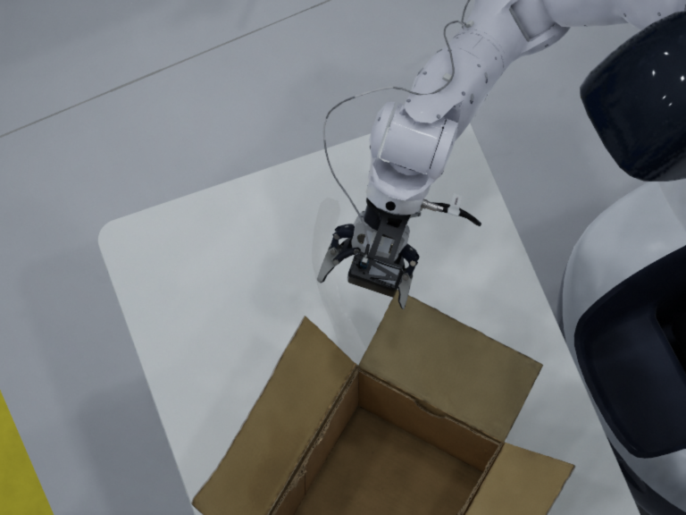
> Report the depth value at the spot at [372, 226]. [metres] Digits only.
3.04
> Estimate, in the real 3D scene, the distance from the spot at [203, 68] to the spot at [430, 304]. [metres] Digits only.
0.99
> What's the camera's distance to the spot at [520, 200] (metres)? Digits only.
4.13
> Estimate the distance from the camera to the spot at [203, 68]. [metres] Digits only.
4.23
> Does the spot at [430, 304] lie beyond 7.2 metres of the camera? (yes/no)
No.
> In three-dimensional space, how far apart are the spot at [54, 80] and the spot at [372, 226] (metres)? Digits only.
1.33
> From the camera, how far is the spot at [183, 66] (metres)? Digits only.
4.23
